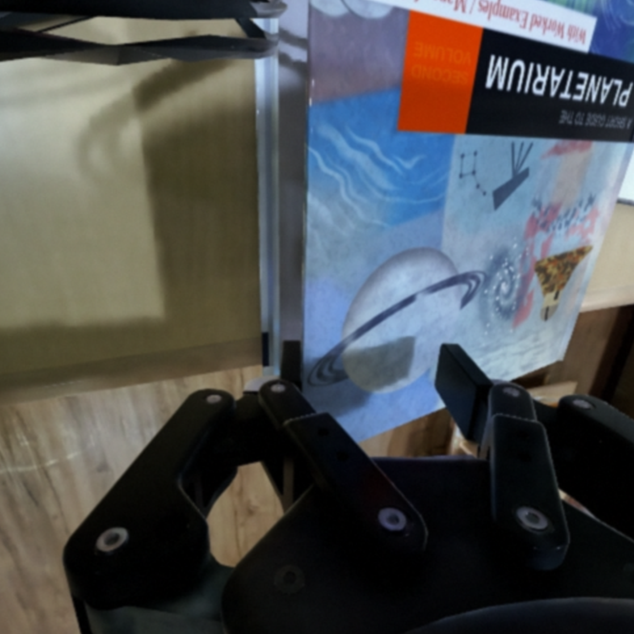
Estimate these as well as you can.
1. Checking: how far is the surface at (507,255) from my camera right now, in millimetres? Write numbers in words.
one hundred eighty-nine millimetres
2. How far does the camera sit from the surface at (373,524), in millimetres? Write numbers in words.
seventy millimetres
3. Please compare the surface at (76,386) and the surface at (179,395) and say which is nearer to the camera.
the surface at (76,386)
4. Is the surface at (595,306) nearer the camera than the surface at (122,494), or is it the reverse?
the surface at (122,494)
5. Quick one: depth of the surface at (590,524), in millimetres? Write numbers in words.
eighty millimetres
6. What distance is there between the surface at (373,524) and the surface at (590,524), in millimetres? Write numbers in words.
forty-six millimetres
